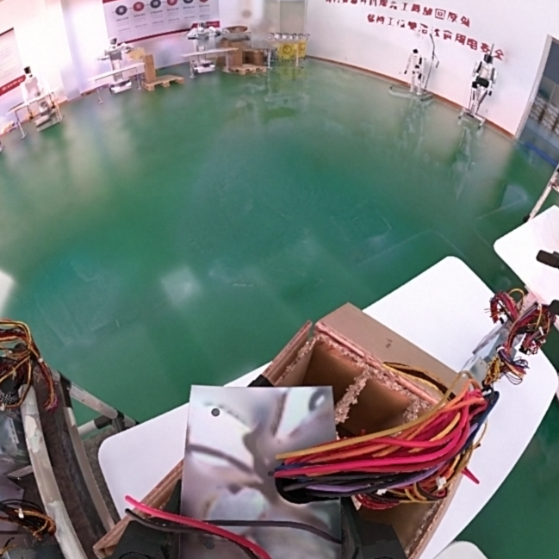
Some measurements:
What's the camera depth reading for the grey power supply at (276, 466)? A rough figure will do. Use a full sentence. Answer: From where the picture was taken, the grey power supply at (276, 466) is about 0.1 m away.
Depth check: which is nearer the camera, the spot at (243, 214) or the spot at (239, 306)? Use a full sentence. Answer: Looking at the spot at (243, 214) and the spot at (239, 306), the camera sits closer to the spot at (239, 306).
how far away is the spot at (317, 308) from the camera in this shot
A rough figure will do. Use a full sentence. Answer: In this image, the depth of the spot at (317, 308) is roughly 1.4 m.
